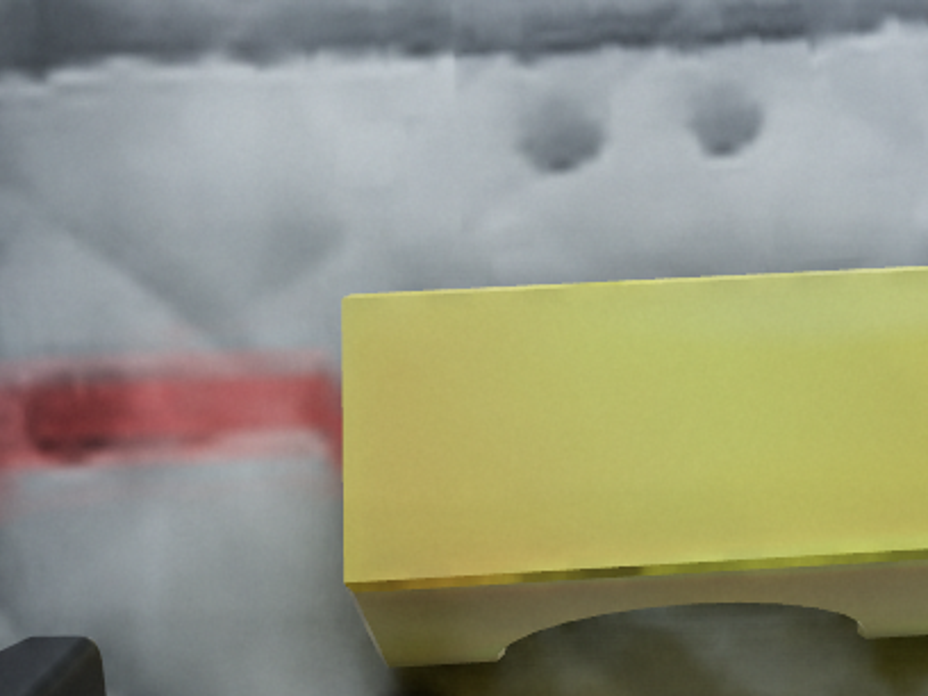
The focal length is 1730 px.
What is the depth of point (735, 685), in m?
0.169
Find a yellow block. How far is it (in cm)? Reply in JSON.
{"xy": [915, 519], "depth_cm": 14.5}
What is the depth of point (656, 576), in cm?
14.4
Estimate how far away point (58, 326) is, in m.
0.181
